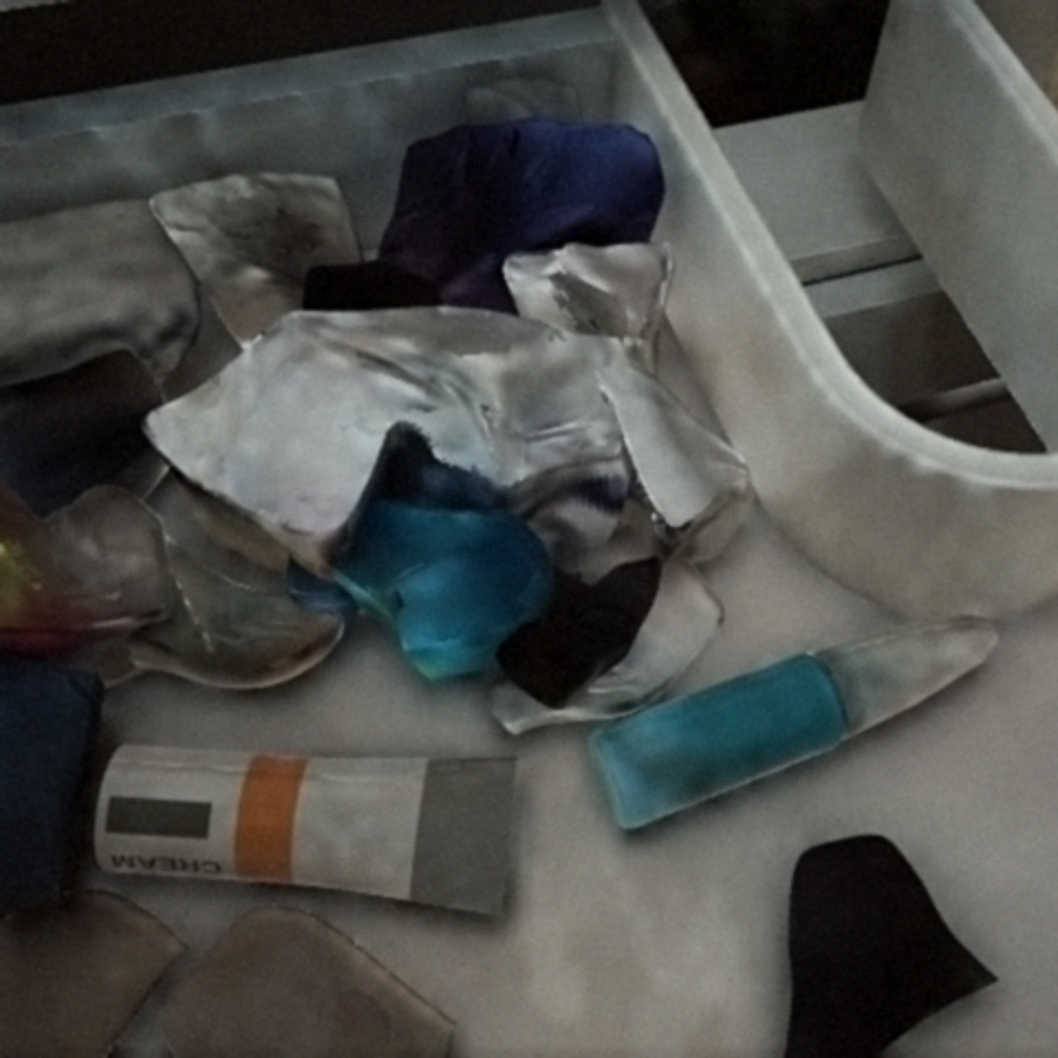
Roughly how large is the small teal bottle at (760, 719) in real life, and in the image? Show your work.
Physical span ≈ 11.7 cm
Edge pixels: (597, 785), (993, 627)
Apparent span = √((993 − 597)² + (785 − 627)²) = 426 px
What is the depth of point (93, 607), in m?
0.33
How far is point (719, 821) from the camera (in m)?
0.36
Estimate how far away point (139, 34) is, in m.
0.85
